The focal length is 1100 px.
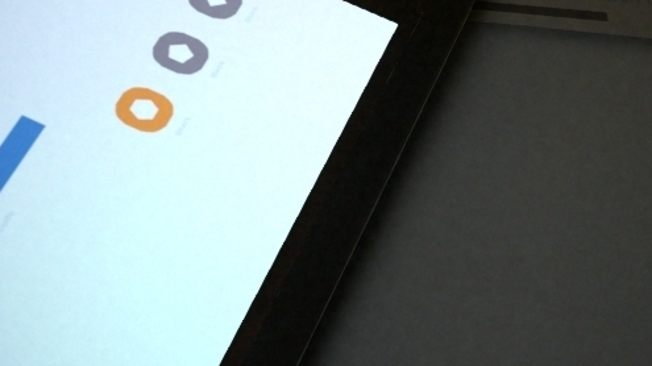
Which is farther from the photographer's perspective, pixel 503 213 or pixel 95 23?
pixel 95 23

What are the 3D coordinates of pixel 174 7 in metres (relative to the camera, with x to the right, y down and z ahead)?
(-0.061, -0.071, 0.442)

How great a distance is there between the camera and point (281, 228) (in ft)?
1.329

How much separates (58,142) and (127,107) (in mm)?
29

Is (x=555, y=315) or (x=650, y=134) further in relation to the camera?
(x=650, y=134)

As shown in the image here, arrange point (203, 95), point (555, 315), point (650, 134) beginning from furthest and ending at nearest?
1. point (203, 95)
2. point (650, 134)
3. point (555, 315)

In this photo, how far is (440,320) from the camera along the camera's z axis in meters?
0.387

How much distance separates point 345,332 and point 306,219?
4.4 cm

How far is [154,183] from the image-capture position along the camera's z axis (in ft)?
1.338

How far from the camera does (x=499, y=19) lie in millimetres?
461

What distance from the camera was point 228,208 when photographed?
40.6 centimetres

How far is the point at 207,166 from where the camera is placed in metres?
0.413

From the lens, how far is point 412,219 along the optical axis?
419 mm

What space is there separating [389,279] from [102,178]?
0.368 feet

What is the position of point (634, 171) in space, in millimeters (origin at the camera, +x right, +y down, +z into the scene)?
(111, -4, 392)

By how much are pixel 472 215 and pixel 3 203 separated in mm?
171

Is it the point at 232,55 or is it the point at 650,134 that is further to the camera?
the point at 232,55

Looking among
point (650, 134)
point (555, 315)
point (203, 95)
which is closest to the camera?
point (555, 315)

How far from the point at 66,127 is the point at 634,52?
0.220m

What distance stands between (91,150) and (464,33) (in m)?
0.166

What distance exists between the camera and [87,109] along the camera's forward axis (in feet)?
1.373

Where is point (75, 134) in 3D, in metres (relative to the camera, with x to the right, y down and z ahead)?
(-0.093, -0.018, 0.413)

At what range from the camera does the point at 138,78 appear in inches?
16.79
